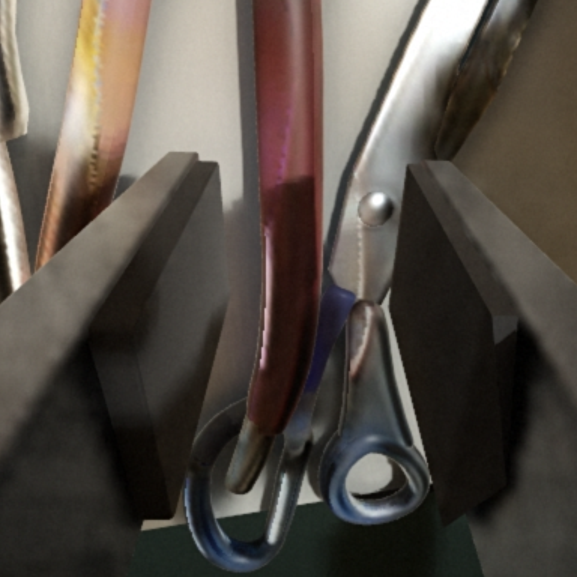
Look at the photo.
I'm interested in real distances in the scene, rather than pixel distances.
Quick check: how far is the spot at [413, 353] from the spot at [501, 547]? Roughly is fine. around 3cm
Quick check: how far is the spot at [292, 462] from the spot at [50, 214]? Roughly is fine. around 9cm
Quick check: how far is the spot at [418, 138] from the spot at [287, 114]? Roughly is fine. around 3cm
How far does the spot at [501, 547] lie from the point of view of this shot? Roughly is fine. around 4cm
The spot at [418, 138] is less than 5.4cm from camera, true? no
